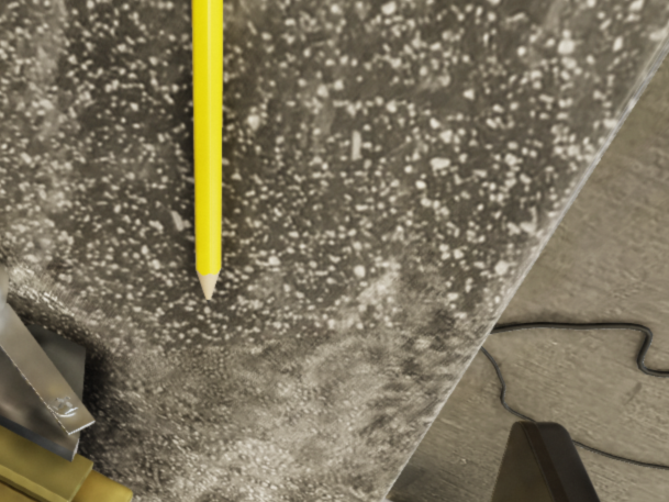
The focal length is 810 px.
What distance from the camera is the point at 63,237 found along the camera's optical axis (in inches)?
10.05

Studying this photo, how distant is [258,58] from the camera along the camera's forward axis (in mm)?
204

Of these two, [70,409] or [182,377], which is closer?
[70,409]

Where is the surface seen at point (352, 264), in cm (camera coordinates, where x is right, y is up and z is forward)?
(0.4, -0.4, 23.1)

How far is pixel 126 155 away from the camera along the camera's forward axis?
231 mm

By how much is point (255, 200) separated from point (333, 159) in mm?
27

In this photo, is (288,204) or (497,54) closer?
(497,54)

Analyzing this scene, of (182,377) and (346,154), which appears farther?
(182,377)

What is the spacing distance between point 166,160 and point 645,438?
4.099 ft

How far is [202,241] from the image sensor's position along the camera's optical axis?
230 millimetres

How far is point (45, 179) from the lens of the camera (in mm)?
244

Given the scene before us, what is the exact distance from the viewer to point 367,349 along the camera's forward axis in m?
0.246

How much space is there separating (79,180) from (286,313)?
75mm

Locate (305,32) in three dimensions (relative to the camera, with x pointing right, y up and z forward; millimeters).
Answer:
(-7, 53, 197)

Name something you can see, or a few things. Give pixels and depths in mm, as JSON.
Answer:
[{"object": "black power cord", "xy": [644, 348], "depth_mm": 1223}]

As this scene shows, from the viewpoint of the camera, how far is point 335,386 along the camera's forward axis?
258 millimetres

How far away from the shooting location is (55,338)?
10.98 inches

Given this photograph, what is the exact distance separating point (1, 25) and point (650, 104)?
0.959 m
